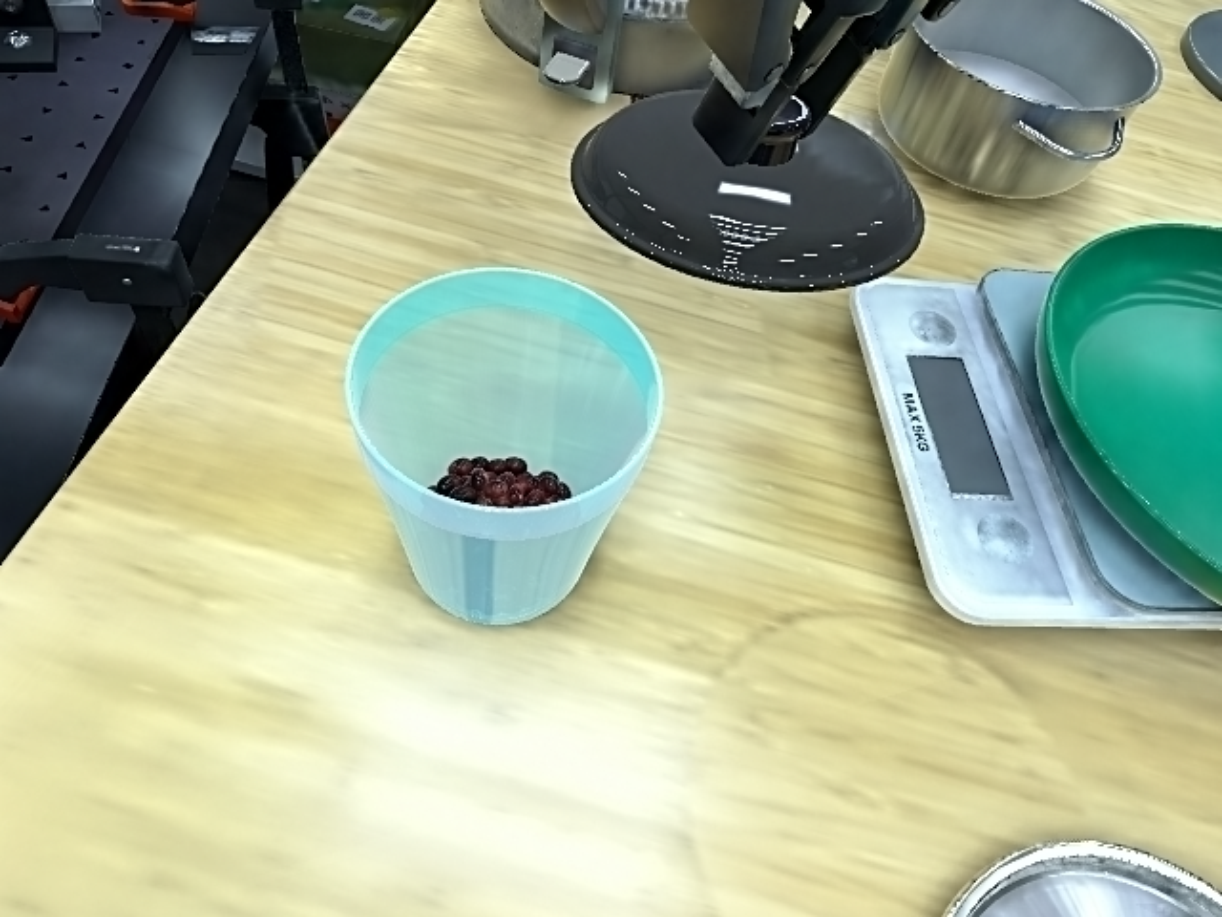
**Question:** How wide must the gripper open to fit around the teal cup?
**Answer:** In reality, the teal cup is 73 millimetres wide.

**Question:** What is the direct line distance between the teal cup seen at (489, 365) and the red beans seen at (495, 482)?
**Answer:** The segment joining the teal cup seen at (489, 365) and the red beans seen at (495, 482) has a length of 37 millimetres.

**Question:** Could you estimate how far the teal cup is from the camera?
**Answer:** Measured from the camera, the teal cup is 242 millimetres away.

